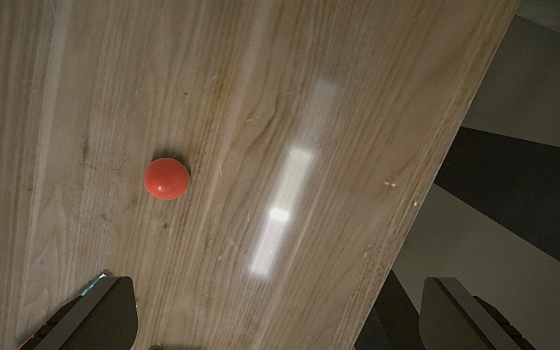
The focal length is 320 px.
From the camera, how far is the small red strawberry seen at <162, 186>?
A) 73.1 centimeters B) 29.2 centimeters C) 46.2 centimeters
B)
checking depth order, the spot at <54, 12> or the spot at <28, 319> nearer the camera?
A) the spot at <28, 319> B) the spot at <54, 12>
B)
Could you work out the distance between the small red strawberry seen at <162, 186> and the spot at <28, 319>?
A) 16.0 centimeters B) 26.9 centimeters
B)
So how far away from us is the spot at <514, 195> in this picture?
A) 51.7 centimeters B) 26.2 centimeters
A)
